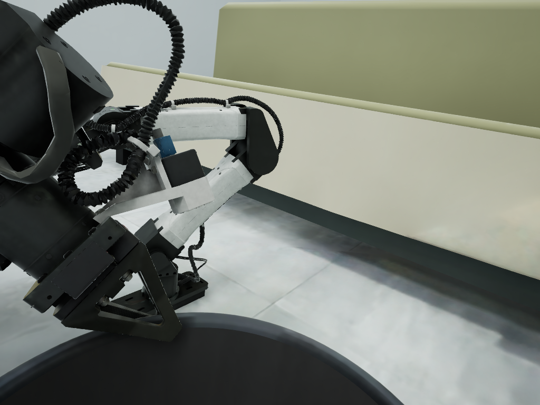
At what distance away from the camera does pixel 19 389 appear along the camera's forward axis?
0.663 feet

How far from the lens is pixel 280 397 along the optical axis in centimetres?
28.6

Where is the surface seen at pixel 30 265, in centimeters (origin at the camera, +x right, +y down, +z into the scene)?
(-15.2, 4.0, 21.5)

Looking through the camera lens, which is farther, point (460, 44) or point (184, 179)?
point (460, 44)

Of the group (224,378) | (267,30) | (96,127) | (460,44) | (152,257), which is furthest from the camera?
(267,30)

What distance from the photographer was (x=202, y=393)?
0.952 ft

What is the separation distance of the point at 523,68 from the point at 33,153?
4.661 ft

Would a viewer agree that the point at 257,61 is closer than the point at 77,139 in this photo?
No

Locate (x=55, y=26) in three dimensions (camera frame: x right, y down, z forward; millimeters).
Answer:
(-141, -115, 223)

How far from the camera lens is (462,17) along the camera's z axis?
1.209 meters

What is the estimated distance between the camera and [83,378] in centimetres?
23.6

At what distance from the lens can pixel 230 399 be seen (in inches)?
11.57

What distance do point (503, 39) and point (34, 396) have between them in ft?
4.893

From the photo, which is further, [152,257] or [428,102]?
[428,102]

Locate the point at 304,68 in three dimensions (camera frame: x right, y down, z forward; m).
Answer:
(0.161, -0.635, 1.612)

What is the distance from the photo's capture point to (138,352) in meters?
0.261

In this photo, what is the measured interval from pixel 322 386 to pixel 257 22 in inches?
70.79

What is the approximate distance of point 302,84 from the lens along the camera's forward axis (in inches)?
64.22

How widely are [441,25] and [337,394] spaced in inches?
55.08

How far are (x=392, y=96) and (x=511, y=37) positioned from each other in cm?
41.8

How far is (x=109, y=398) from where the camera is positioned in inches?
10.00

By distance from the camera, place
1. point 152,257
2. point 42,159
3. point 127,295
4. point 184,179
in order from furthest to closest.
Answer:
point 127,295 > point 152,257 > point 184,179 > point 42,159

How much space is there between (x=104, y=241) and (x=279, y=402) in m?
0.198
